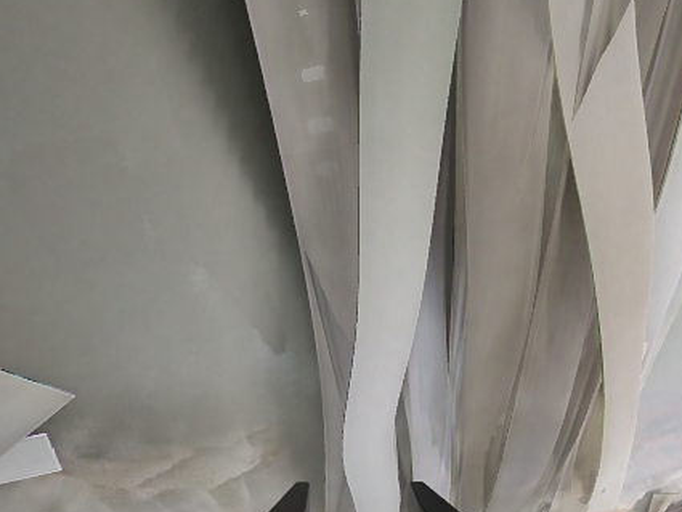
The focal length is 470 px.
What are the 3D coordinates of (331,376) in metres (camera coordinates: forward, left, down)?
(0.147, 0.003, 0.038)

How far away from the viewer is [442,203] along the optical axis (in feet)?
0.379

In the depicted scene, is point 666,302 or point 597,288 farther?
point 666,302

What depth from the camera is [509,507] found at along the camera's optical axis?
0.224 metres

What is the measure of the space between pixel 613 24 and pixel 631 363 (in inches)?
4.02

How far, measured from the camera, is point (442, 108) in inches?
3.58

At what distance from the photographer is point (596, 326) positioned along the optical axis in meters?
0.142

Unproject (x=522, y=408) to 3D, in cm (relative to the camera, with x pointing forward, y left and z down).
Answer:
(15.7, -6.1, 5.1)

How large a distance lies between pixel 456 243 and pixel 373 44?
0.058 m

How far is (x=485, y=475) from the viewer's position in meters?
0.198

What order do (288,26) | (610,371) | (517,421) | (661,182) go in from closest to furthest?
(288,26)
(661,182)
(610,371)
(517,421)

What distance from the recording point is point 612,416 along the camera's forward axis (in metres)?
0.159

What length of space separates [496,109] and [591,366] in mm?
101

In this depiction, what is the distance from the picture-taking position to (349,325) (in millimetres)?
130

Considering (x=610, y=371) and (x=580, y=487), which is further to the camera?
(x=580, y=487)

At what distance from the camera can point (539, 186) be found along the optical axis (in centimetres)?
10.5
